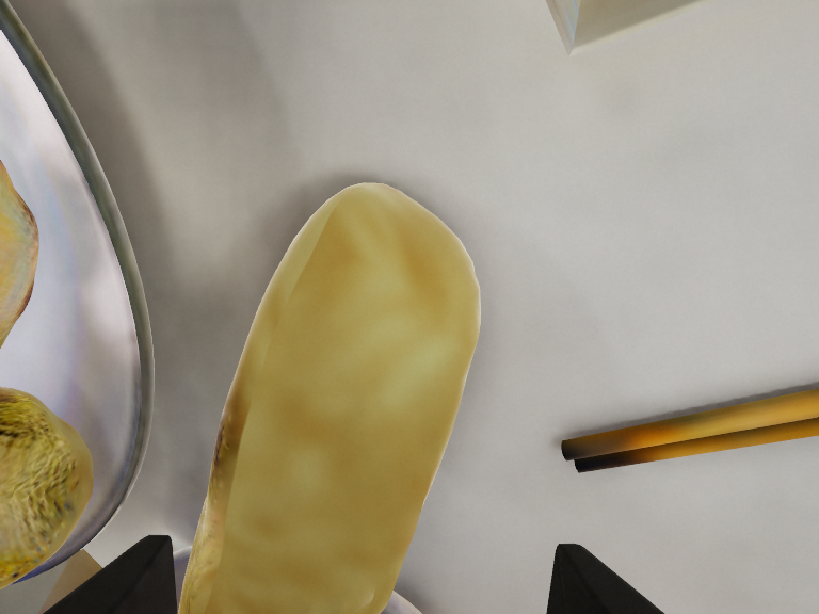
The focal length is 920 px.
[request] How much further along its pointing direction must the tool tip go to reach the level of the wooden chopsticks at (616, 459)?
Options: 1 centimeter | 2 centimeters | 5 centimeters | 3 centimeters
[reply] 5 centimeters
[request] fingertips to the point at (25, 270), full move in tool frame pls
Options: 6 centimeters right, then 2 centimeters up, then 5 centimeters forward | 6 centimeters left, then 2 centimeters down, then 5 centimeters forward | 6 centimeters right, then 2 centimeters down, then 5 centimeters forward | 6 centimeters left, then 2 centimeters up, then 5 centimeters forward
[reply] 6 centimeters left, then 2 centimeters up, then 5 centimeters forward
[request] Sighting down the gripper, is the point at (76, 480) within 4 centimeters of that line?
Options: Yes | No
[reply] No
[request] How far does the hand need to go straight ahead to be even with the light brown wooden chopstick at (802, 409)?
Options: 4 centimeters | 6 centimeters
[reply] 4 centimeters
